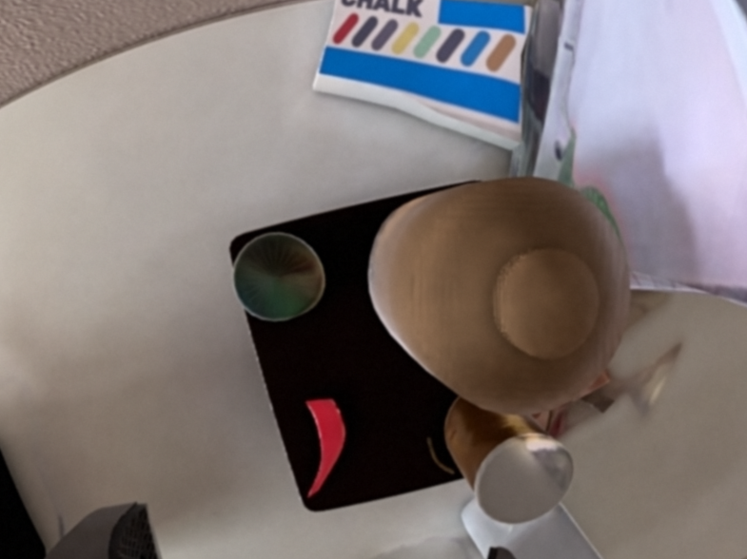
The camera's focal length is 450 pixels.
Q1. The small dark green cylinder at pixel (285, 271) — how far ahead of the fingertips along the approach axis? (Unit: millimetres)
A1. ~68 millimetres

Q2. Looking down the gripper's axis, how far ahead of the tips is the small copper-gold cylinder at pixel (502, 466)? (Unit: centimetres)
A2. ~4.7 centimetres

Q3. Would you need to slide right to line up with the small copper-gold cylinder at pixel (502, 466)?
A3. yes

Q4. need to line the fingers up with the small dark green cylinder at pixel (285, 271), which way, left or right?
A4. left

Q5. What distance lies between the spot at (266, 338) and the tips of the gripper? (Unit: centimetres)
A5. ~11.8 centimetres

